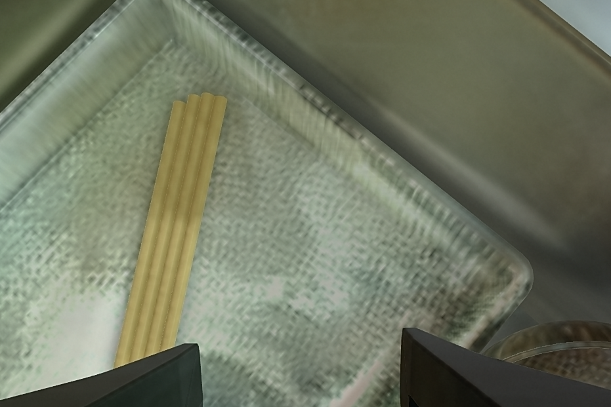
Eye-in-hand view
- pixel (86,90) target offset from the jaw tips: 4.4 inches to the left, 0.7 inches up and 8.6 inches forward
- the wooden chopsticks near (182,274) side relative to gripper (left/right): left
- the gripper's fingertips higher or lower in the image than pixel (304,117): lower
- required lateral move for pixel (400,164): right
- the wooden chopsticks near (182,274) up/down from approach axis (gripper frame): 2.3 inches down
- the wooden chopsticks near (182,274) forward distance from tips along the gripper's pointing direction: 6.9 inches
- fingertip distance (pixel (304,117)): 7.9 inches
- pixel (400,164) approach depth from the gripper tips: 6.8 inches
